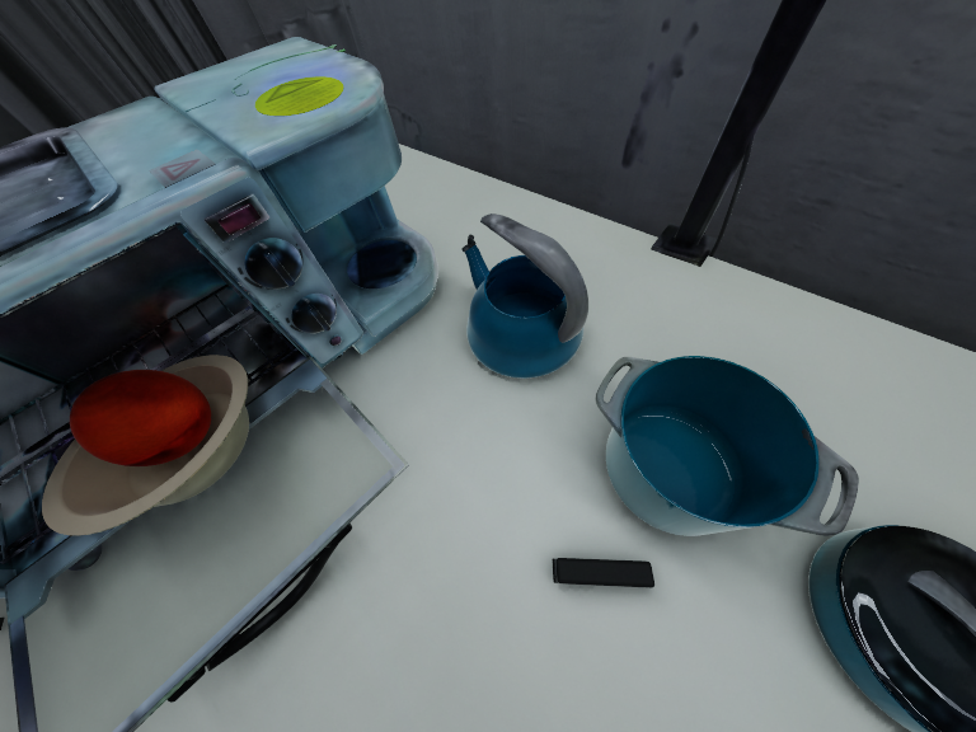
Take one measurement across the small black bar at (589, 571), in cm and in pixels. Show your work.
Real size ≈ 6.7 cm
Edge pixels: (552, 570), (652, 574)
Apparent size = √((652 - 552)² + (574 - 570)²) = 100 px
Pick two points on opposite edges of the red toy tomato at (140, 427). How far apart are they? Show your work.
Real size ≈ 6.8 cm
Edge pixels: (140, 370), (140, 466)
Apparent size = 466 - 370 = 96 px
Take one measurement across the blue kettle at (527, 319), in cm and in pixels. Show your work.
Real size ≈ 13.8 cm
Edge pixels: (522, 223), (531, 377)
Apparent size = √((531 - 522)² + (377 - 223)²) = 154 px
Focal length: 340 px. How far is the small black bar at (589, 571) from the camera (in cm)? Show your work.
Depth = focal length · real size / apparent size = 340 · 6.7 / 100 = 22.8 cm
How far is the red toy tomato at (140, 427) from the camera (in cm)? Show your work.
Depth = focal length · real size / apparent size = 340 · 6.8 / 96 = 24.1 cm
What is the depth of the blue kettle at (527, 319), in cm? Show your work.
Depth = focal length · real size / apparent size = 340 · 13.8 / 154 = 30.5 cm
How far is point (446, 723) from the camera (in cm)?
21.6
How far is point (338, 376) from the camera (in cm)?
36.3
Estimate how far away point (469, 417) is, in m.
0.325
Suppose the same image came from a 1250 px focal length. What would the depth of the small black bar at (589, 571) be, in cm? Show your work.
Depth = focal length · real size / apparent size = 1250 · 6.7 / 100 = 83.8 cm
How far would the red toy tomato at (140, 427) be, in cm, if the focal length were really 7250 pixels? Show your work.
Depth = focal length · real size / apparent size = 7250 · 6.8 / 96 = 513.5 cm
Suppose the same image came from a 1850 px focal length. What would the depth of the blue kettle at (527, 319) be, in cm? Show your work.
Depth = focal length · real size / apparent size = 1850 · 13.8 / 154 = 165.8 cm
